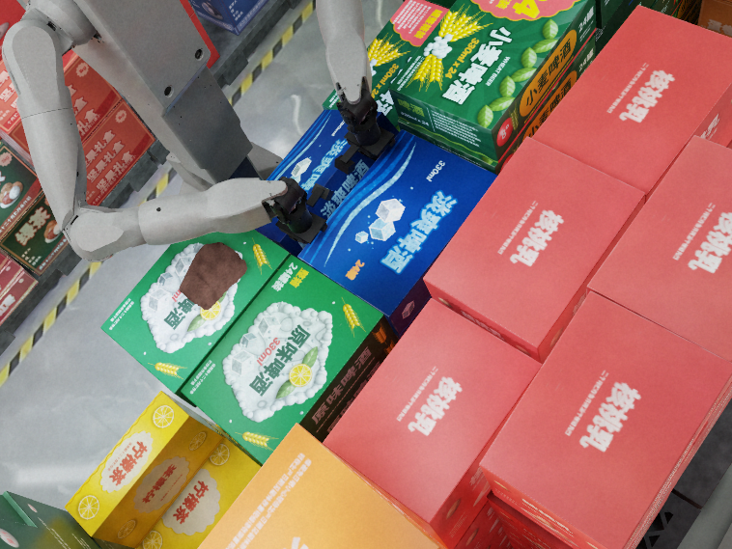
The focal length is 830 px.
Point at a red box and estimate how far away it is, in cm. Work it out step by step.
Position in the image: (657, 73)
Endpoints: (604, 172), (716, 32)
Apparent size = sqrt((716 - 604)^2 + (172 - 32)^2) = 179 px
Physical size: about 35.9 cm
Distance from the camera = focal length * physical size / apparent size = 830 * 35.9 / 179 = 166.5 cm
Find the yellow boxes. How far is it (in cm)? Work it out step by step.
Position in the image: (133, 486)
Endpoints: (92, 537), (195, 412)
Apparent size = sqrt((195 - 92)^2 + (537 - 412)^2) = 162 px
Physical size: about 40.7 cm
Distance from the camera = focal length * physical size / apparent size = 830 * 40.7 / 162 = 208.5 cm
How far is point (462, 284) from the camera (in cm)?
155.2
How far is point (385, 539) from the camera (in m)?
1.274
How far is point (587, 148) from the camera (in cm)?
158.2
